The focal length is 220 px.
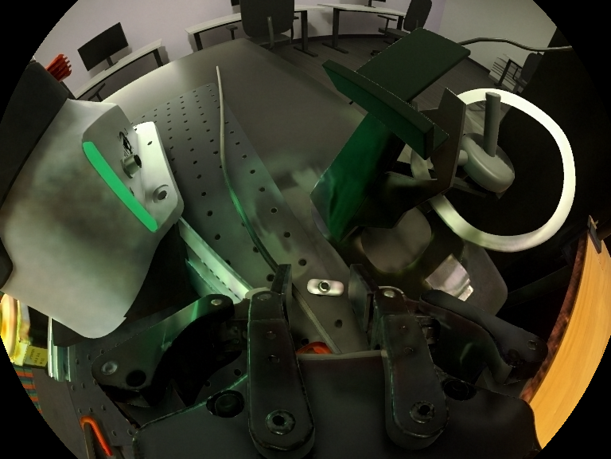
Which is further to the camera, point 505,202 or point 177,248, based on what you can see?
point 505,202

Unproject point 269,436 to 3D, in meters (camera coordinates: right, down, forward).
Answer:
(-0.006, 0.033, 0.025)

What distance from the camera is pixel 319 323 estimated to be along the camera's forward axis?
0.117 meters

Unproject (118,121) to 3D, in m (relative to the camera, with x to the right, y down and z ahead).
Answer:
(-0.157, -0.091, 0.125)

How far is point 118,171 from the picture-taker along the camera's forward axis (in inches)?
4.00

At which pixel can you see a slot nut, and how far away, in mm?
(313, 287), 147 mm

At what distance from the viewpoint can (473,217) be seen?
0.576 metres

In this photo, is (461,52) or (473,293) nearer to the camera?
(461,52)

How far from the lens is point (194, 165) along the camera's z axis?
20.8 cm

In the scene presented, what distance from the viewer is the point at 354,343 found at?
0.130 m

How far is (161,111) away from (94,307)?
326 millimetres

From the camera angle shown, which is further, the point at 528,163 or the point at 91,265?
the point at 528,163

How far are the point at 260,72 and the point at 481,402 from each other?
47.6cm

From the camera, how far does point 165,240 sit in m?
0.131

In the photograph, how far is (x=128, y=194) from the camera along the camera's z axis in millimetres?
98

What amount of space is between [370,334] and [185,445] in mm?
85

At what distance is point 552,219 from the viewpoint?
64 millimetres

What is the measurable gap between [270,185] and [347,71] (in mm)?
121
